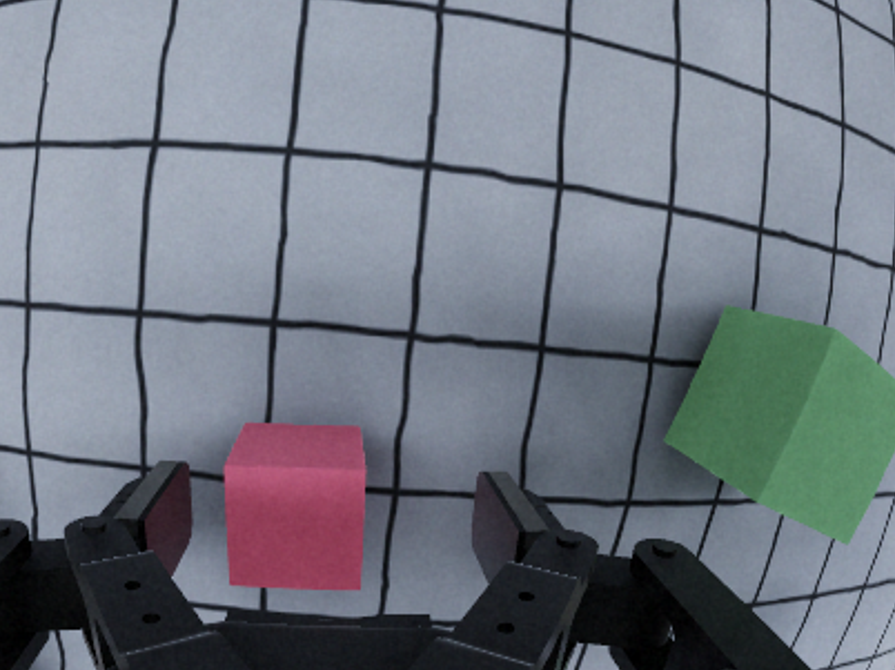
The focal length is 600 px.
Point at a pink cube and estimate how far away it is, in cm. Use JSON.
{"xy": [283, 510], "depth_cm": 14.0}
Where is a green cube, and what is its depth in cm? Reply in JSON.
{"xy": [791, 455], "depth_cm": 12.8}
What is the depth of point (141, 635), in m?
0.07
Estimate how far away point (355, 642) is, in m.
0.08
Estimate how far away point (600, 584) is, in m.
0.10
